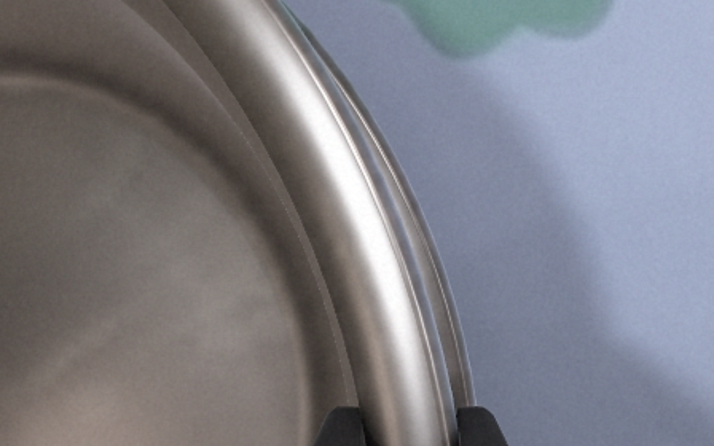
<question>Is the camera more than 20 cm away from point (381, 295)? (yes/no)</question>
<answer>No</answer>
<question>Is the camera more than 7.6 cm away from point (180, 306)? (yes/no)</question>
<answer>Yes</answer>
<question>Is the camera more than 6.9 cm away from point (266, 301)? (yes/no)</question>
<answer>Yes</answer>
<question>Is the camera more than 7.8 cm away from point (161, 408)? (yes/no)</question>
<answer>Yes</answer>
